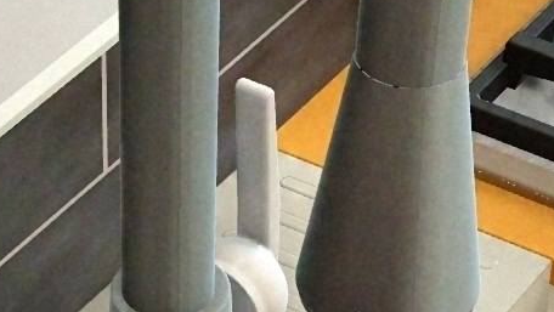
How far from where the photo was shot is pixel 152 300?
720 millimetres

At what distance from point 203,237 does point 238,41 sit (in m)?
0.17

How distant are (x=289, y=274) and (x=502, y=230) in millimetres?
78

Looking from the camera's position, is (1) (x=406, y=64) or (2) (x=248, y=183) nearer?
(1) (x=406, y=64)

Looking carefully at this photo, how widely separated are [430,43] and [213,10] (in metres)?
0.09

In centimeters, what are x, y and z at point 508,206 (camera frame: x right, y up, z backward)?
(8.1, -1.8, -88.9)

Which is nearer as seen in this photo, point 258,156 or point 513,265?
point 258,156

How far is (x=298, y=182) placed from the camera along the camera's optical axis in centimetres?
89.6

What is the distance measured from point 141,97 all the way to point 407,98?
97 millimetres

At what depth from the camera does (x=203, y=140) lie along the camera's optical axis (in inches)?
27.18

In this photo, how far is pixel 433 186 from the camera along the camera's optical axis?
0.62 meters

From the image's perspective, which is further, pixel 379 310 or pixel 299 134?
pixel 299 134

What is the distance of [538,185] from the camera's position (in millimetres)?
888

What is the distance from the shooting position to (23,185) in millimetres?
777

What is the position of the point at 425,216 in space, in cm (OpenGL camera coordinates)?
(3.6, -1.5, -62.4)

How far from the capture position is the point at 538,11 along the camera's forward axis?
0.97 m

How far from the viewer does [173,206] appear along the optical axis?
0.70 m
